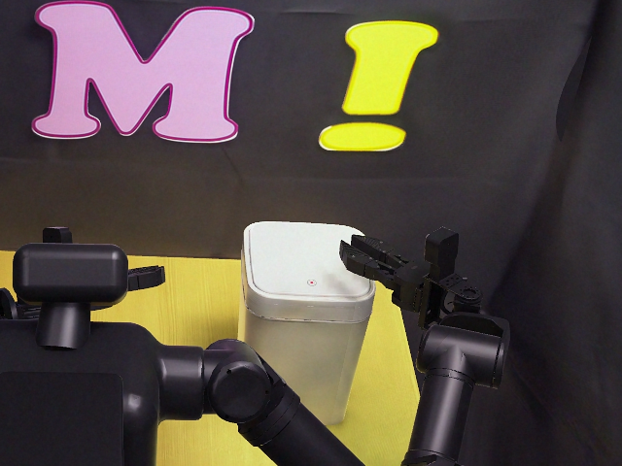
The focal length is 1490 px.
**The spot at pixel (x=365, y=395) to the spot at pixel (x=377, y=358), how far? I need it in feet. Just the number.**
0.4

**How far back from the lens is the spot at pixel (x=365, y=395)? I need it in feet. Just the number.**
8.9

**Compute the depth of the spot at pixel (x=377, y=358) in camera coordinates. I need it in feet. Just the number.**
9.2

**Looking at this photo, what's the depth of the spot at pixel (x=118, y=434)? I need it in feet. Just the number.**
5.6

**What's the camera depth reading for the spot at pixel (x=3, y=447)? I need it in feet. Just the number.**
5.5

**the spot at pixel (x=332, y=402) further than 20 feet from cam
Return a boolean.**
false

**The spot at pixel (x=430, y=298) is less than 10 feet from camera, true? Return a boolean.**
true

